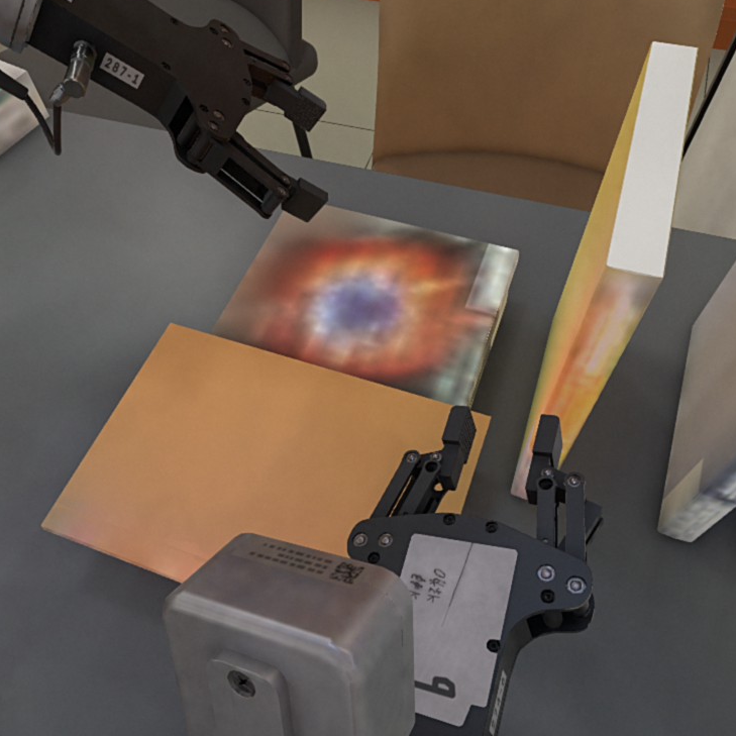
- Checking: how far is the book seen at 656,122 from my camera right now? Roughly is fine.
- Approximately 0.29 metres
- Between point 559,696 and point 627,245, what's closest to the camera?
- Point 627,245
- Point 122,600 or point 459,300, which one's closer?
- Point 122,600
